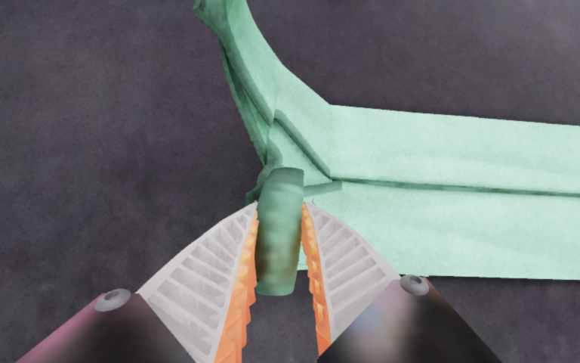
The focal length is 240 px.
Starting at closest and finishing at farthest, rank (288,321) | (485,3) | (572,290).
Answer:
1. (288,321)
2. (572,290)
3. (485,3)

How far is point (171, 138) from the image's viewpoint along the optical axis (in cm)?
22.9

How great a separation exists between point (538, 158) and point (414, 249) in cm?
16.2

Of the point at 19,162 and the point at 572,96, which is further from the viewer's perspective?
the point at 572,96

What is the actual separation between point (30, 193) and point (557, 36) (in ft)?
1.898

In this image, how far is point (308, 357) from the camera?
0.193 m

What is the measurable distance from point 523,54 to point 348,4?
0.211 metres

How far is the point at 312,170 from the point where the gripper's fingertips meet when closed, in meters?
0.128

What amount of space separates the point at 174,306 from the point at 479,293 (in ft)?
0.872

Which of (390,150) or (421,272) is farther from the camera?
(390,150)

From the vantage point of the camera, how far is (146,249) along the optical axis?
0.204 metres

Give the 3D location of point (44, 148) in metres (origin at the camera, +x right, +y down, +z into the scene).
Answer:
(-0.219, -0.029, 0.218)

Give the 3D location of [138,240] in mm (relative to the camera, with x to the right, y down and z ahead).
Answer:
(-127, 50, 205)

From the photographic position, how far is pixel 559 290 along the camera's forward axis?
22.0 cm

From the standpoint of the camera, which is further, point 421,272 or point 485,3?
point 485,3

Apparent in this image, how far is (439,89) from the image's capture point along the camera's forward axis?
0.863 ft

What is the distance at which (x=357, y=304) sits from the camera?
0.136 ft

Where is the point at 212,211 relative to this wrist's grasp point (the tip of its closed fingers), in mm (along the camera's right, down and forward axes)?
(-65, 12, 138)

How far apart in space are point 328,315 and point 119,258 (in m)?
0.222

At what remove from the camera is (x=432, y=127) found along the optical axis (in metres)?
0.240

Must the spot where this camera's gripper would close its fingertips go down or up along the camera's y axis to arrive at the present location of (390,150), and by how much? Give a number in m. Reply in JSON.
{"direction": "up", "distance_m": 0.043}

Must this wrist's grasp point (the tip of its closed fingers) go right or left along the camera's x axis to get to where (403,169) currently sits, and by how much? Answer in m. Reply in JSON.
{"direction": "right", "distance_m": 0.109}

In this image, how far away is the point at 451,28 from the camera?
0.935 feet

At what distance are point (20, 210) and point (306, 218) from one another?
0.269 metres

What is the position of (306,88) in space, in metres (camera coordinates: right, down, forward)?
(0.014, -0.076, 0.200)

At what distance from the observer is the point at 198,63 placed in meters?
0.250

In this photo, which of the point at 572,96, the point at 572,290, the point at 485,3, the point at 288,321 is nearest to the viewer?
the point at 288,321
